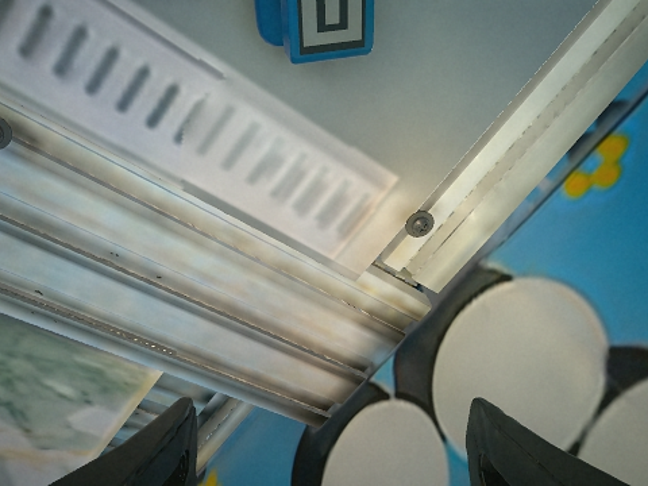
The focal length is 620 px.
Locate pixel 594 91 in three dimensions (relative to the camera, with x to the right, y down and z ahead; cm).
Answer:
(11.0, -6.2, 25.3)

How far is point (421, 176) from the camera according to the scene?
0.816 feet

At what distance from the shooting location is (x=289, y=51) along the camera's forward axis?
178mm

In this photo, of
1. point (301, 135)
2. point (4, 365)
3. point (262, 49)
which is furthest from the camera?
point (4, 365)

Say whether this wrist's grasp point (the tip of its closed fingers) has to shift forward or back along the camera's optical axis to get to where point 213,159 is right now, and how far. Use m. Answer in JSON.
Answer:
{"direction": "forward", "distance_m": 0.070}

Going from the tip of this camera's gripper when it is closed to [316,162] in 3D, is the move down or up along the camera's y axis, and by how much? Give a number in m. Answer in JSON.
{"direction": "up", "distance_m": 0.075}

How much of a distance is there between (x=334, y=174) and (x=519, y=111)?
0.08 m

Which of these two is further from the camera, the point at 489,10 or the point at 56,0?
the point at 489,10

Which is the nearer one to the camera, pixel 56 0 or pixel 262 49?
pixel 56 0

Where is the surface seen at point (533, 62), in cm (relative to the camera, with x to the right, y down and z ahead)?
(7.9, -6.8, 23.3)

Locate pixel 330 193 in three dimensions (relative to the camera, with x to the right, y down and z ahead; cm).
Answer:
(0.2, -1.9, 24.3)

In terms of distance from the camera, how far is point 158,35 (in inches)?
7.78

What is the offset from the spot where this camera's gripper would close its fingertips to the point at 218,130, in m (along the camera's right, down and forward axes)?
(-0.039, -0.085, 0.064)

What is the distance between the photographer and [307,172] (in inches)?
9.29

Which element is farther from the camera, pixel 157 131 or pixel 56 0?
pixel 157 131

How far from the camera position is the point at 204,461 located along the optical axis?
381 mm

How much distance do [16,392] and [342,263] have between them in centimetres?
15.0

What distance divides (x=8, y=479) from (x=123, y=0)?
229 millimetres

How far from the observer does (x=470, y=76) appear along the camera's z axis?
230mm

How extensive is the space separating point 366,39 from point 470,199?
119 millimetres

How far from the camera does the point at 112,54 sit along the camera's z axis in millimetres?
197

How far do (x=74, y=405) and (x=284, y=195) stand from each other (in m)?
0.14

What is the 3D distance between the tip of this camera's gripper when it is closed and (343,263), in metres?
0.12

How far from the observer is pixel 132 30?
0.639ft

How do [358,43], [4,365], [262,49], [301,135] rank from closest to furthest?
1. [358,43]
2. [262,49]
3. [301,135]
4. [4,365]

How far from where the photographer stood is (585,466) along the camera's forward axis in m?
0.11

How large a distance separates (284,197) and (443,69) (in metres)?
0.08
